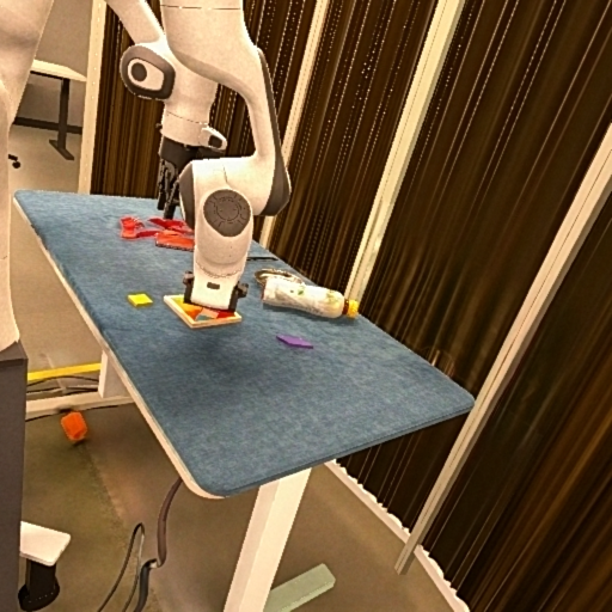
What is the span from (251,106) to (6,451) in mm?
664

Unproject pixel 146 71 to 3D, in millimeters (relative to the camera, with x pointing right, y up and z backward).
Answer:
(-294, 433, -919)

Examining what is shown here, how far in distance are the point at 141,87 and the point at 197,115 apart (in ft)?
0.361

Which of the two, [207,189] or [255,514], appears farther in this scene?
[255,514]

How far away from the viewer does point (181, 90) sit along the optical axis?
36.87 inches

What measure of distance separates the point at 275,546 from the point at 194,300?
585 mm

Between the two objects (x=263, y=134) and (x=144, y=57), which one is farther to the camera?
(x=144, y=57)

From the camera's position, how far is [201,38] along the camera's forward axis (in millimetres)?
656

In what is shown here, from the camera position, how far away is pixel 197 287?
0.828 meters

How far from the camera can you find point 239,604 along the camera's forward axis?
109.9 centimetres

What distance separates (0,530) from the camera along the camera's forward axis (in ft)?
2.817

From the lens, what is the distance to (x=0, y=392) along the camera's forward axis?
0.742 meters

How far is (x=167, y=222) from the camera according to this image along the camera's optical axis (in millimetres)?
1420

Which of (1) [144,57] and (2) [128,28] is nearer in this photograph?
(1) [144,57]

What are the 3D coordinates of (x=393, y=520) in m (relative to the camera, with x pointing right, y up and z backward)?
(0.255, -0.622, -1.447)

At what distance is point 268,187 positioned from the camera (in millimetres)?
803

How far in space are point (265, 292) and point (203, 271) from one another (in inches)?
11.17

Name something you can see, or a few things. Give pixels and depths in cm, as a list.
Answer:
- badge holder (171,243): 130.2 cm
- tangram tray (221,322): 99.1 cm
- bottle (301,300): 111.6 cm
- red lanyard strap (128,232): 130.7 cm
